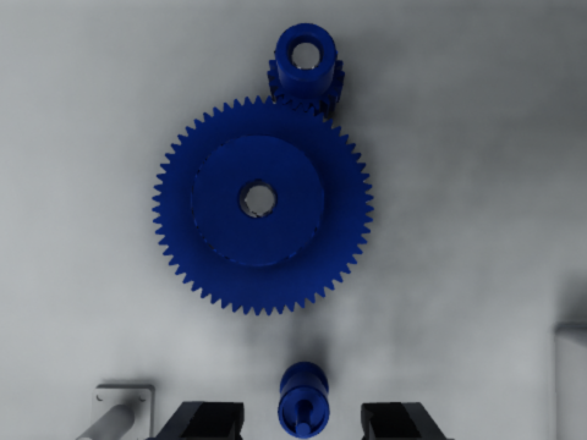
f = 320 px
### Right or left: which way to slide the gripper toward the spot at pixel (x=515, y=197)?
Hmm, right.

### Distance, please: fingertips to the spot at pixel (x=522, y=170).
It's 10 centimetres.

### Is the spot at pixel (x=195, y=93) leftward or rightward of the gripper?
The spot at pixel (x=195, y=93)? left.

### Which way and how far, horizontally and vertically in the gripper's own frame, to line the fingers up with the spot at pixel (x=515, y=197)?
You'd move 7 centimetres to the right and 6 centimetres up.

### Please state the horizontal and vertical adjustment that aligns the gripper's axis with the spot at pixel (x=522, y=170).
The in-plane displacement from the gripper axis to the spot at pixel (x=522, y=170) amounts to 7 centimetres to the right and 7 centimetres up.

